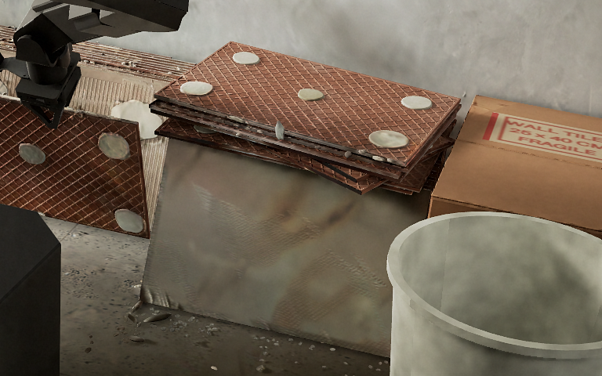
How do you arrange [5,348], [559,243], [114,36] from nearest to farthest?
[5,348], [559,243], [114,36]

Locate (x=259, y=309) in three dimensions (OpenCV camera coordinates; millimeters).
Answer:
(-60, 179, 1776)

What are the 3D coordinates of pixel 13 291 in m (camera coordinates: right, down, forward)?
(-0.319, 0.115, 1.347)

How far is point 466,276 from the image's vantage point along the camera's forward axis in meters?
1.513

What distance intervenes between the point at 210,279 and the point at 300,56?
0.439 meters

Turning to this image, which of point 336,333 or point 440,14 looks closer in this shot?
point 336,333

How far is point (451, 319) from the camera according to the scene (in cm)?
126.1

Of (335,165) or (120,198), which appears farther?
(120,198)

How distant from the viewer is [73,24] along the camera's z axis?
5.357ft

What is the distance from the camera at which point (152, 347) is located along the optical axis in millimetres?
1711

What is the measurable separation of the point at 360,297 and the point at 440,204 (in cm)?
22.1

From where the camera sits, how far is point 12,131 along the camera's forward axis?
1.910 meters

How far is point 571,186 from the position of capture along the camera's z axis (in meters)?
1.669

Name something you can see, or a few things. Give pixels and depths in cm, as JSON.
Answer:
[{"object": "brown tile", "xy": [349, 117], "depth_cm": 176.7}]

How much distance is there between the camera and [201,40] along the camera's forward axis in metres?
2.049

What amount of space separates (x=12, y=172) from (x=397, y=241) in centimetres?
81.8

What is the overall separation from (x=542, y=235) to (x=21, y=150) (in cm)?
86.9

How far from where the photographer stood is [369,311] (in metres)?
1.744
